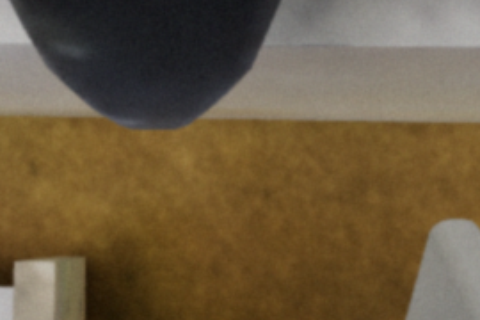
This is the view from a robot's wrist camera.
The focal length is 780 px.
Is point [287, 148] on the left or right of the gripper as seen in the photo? Right.
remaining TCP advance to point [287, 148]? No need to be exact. 32 centimeters.
